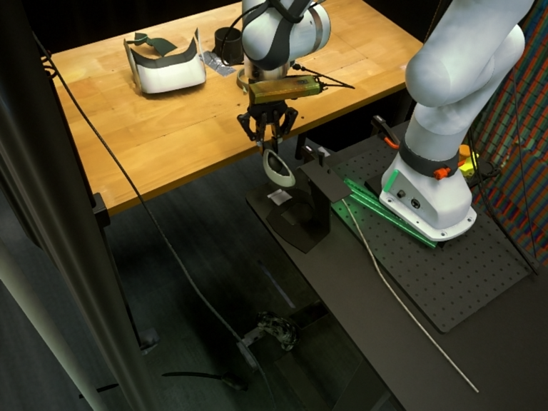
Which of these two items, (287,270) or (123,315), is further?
(287,270)

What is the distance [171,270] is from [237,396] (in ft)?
1.854

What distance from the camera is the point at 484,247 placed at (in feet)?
3.497

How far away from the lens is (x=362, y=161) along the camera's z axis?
1.203 metres

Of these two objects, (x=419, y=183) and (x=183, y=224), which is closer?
(x=419, y=183)

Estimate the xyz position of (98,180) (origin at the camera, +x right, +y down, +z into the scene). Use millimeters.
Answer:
(-396, -57, 1094)

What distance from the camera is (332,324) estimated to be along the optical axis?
185.4 cm

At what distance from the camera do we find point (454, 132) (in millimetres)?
915

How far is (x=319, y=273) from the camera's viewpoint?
3.299 feet

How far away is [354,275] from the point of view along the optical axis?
1.010 metres

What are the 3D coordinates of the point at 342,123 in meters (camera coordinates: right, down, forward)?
(0.310, -0.372, 2.204)

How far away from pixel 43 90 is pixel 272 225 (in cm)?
68.1

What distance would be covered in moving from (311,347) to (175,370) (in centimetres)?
49.7

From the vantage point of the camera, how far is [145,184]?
1.097 metres

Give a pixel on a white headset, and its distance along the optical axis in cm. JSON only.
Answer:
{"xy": [191, 68], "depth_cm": 128.5}

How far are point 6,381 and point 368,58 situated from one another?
158.6cm

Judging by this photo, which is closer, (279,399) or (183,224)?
(279,399)

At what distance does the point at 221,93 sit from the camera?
51.90 inches
